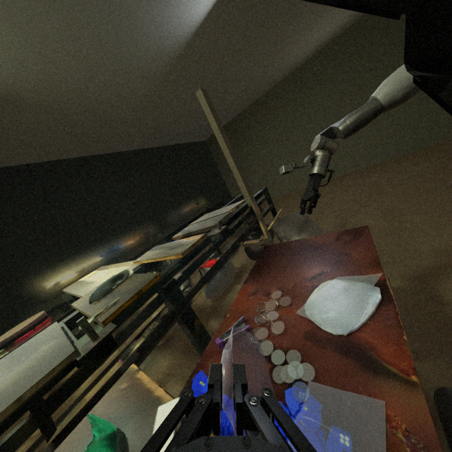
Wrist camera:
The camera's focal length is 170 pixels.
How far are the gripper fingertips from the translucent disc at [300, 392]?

352 millimeters

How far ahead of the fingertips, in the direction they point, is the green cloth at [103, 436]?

116 millimeters

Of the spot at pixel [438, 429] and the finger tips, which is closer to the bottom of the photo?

the spot at pixel [438, 429]

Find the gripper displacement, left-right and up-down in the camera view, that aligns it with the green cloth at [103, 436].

left 175 millimeters, down 186 millimeters

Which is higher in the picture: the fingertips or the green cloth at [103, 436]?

the fingertips

